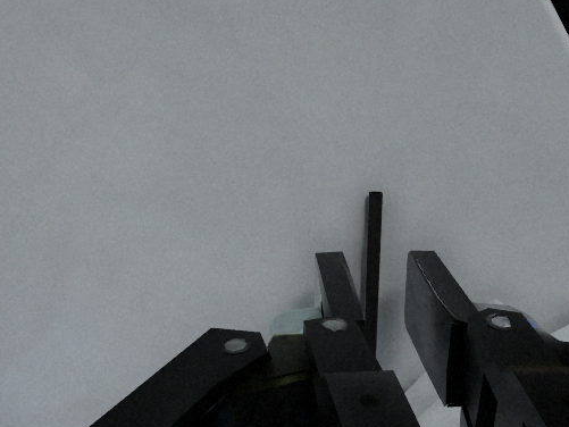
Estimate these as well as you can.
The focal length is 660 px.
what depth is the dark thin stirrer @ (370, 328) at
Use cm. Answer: Somewhere near 18.7 centimetres.
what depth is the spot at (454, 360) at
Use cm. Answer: Somewhere near 13.6 centimetres.
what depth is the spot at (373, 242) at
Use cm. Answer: Somewhere near 18.0 centimetres.
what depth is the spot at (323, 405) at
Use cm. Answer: Somewhere near 10.5 centimetres.
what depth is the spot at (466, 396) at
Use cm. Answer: Somewhere near 13.8 centimetres.
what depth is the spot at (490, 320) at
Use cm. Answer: Somewhere near 12.5 centimetres.
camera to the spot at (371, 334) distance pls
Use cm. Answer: Roughly 18.7 centimetres.
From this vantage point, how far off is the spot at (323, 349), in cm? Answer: It's about 11.6 centimetres away.
